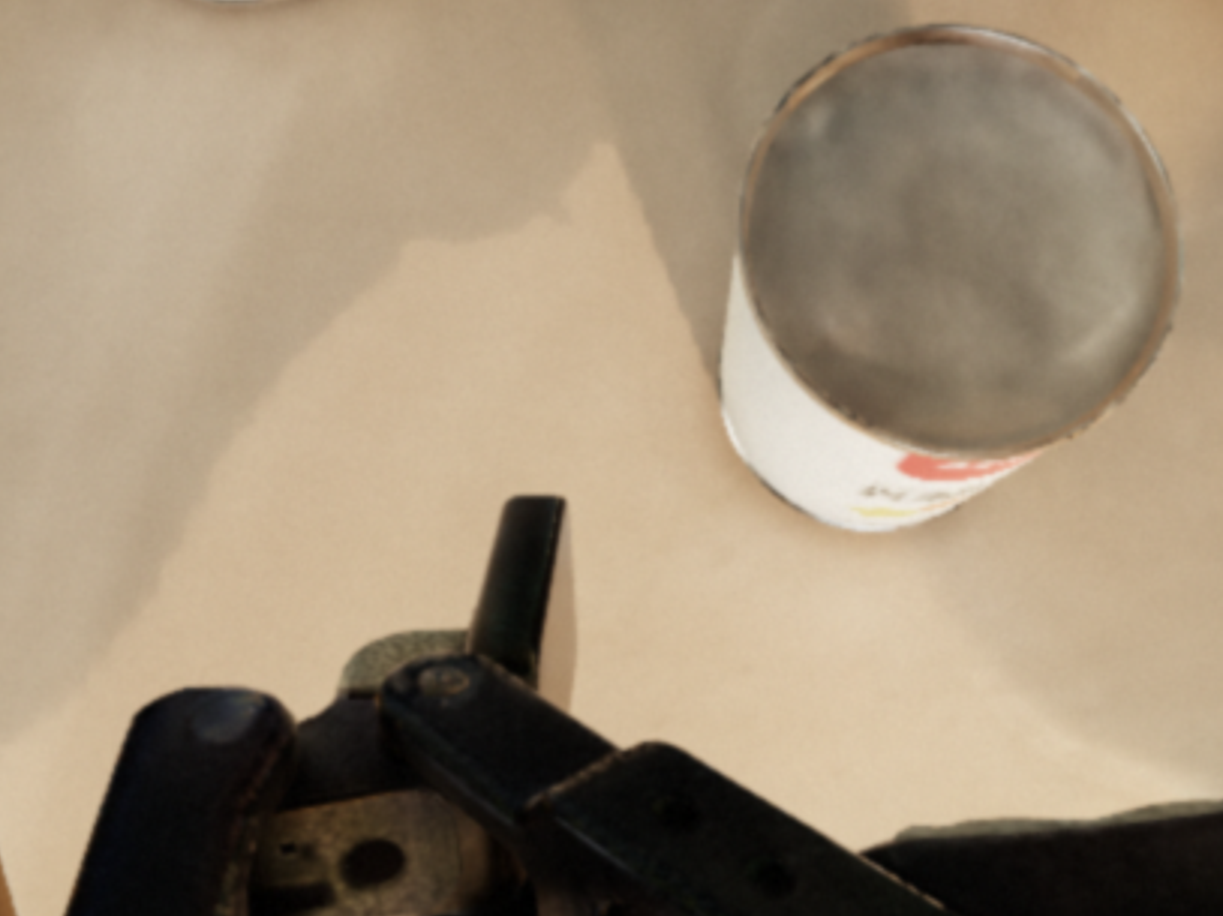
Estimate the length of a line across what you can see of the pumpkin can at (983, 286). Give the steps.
Physical span ≈ 7.4 cm
Endpoints: (736, 256), (1177, 310)
Span in pixels = √((1177 - 736)² + (310 - 256)²) = 444 px
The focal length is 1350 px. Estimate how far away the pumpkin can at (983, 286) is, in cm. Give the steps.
Distance = focal length · physical span / span in pixels = 1350 · 7.4 / 444 = 22.5 cm
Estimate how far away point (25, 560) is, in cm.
30.1
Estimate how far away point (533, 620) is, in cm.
12.4
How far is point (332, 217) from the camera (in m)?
0.33
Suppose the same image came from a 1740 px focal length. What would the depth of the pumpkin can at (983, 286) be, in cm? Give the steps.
Distance = focal length · physical span / span in pixels = 1740 · 7.4 / 444 = 29.0 cm
